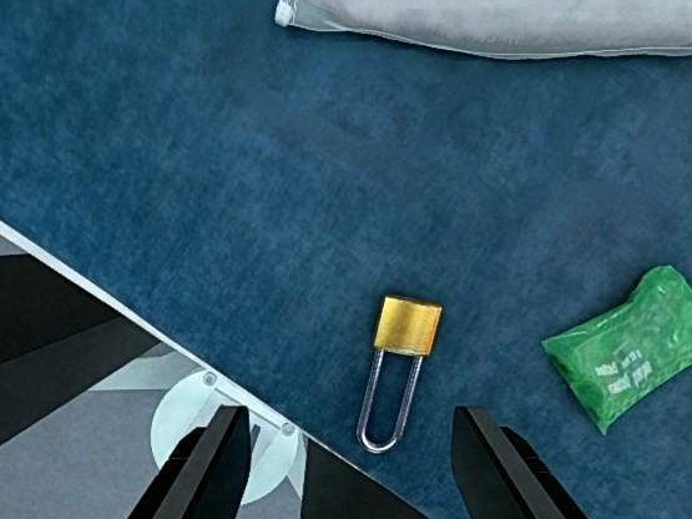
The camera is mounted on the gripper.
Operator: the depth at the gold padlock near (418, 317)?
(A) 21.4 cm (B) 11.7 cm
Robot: A
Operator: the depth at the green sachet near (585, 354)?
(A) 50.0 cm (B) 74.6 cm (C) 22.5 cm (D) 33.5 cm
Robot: C
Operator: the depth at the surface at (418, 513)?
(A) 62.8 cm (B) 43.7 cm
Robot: B
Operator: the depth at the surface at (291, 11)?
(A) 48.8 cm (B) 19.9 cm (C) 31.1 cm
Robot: B
